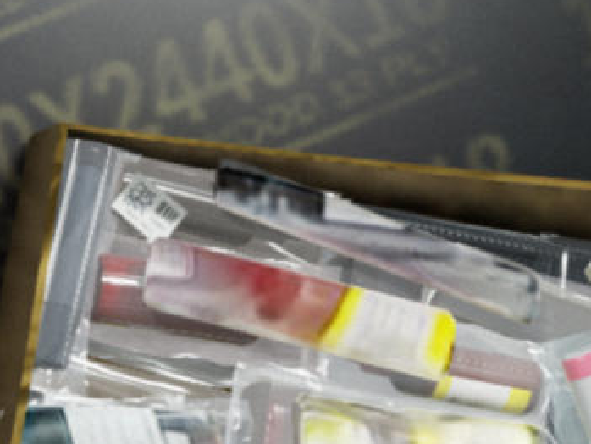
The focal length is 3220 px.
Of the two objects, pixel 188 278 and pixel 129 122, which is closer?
pixel 188 278

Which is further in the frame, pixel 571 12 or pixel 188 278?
pixel 571 12

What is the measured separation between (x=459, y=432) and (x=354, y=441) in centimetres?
4.9

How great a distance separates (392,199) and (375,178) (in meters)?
0.06

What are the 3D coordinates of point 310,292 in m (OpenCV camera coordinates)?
(0.006, 0.029, 1.333)

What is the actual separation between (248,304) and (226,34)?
0.16 m

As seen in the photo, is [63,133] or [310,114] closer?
[63,133]

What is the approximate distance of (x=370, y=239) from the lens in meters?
1.36

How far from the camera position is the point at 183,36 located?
1.43m

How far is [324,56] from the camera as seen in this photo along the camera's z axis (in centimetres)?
144.9

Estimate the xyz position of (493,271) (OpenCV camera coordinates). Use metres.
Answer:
(0.084, 0.021, 1.369)

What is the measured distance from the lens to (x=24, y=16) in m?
1.40

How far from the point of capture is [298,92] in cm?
144.3

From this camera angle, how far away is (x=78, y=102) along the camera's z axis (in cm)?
140.7

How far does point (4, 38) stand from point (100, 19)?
0.04 m

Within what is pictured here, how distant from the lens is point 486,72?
147.6 cm

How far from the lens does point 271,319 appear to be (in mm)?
1332
